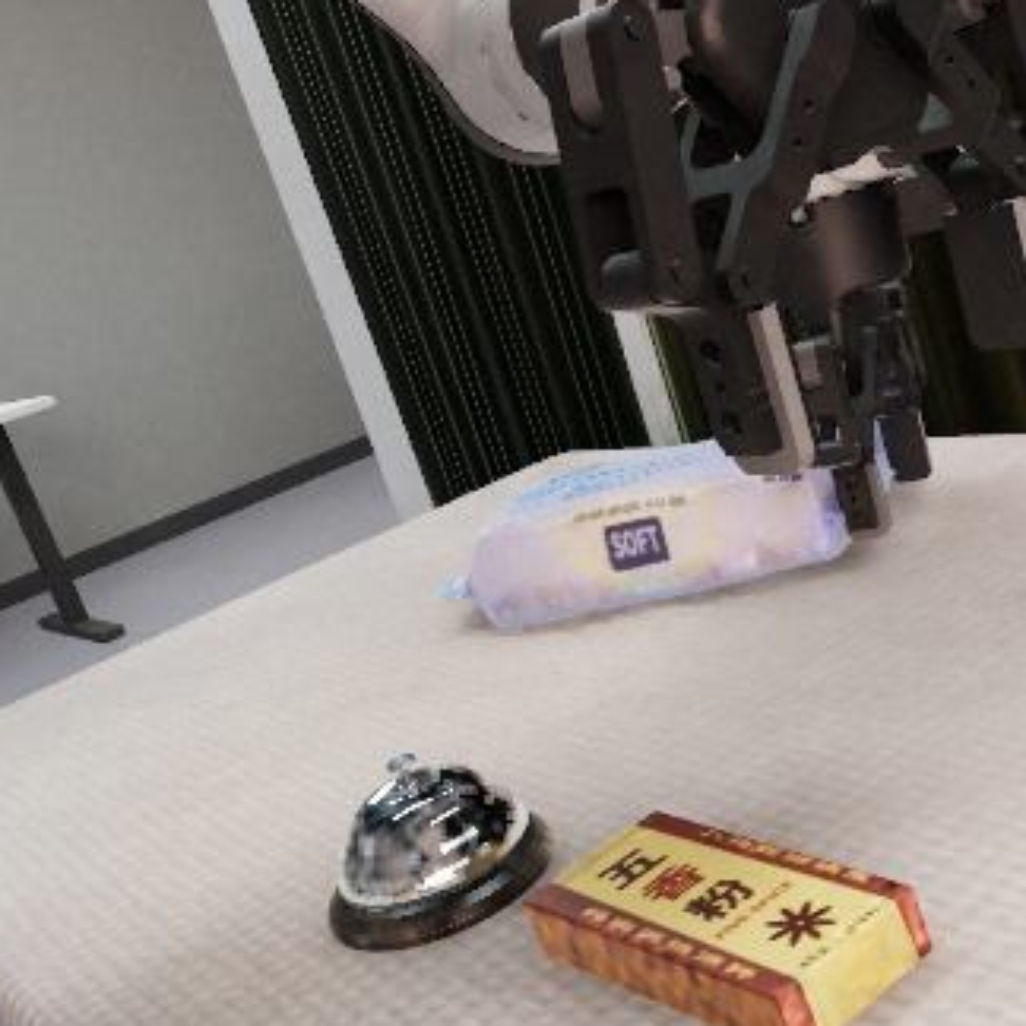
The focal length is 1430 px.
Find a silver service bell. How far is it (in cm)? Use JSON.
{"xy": [413, 840], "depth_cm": 47.6}
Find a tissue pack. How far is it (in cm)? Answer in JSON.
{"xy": [647, 530], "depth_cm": 72.4}
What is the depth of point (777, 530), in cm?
70.9
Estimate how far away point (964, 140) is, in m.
0.350
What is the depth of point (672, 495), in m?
0.721
